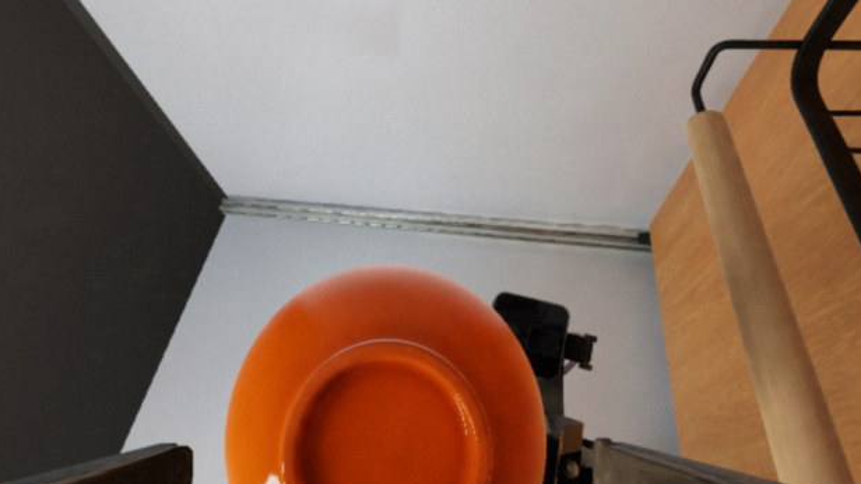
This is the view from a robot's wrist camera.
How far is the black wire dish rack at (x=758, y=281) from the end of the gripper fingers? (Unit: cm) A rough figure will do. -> 18 centimeters away.
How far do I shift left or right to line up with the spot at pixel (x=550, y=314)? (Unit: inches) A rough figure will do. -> 3 inches to the right or so.
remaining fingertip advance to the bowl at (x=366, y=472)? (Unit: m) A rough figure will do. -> 0.03 meters ahead.
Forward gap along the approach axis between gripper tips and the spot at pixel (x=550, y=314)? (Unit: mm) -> Around 164 millimeters forward.
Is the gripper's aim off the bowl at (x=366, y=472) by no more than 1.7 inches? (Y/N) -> Y
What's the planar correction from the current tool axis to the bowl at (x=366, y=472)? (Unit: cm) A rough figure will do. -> Go 1 centimeter to the left and 2 centimeters down.
